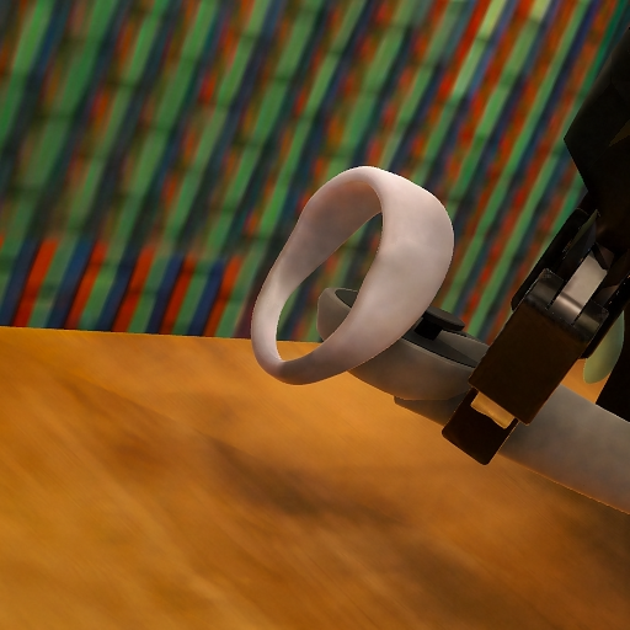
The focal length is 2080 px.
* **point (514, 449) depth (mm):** 792
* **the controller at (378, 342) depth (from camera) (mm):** 757
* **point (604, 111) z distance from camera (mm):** 703
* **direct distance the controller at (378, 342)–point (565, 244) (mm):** 77
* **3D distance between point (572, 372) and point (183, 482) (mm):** 362
